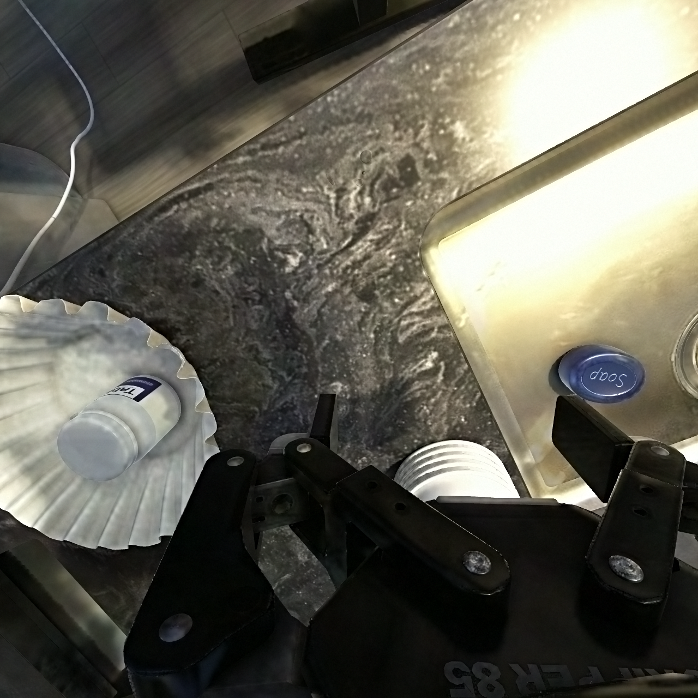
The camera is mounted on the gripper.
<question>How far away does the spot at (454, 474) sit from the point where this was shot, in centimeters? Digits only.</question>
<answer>25.0</answer>
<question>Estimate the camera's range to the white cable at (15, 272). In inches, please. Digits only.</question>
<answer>23.0</answer>
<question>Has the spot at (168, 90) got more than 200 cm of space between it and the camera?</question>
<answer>No</answer>
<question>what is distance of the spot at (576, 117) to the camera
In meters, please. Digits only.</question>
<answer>0.218</answer>
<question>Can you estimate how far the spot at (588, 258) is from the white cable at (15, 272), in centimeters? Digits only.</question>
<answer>76.5</answer>
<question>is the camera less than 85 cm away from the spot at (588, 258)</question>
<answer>Yes</answer>
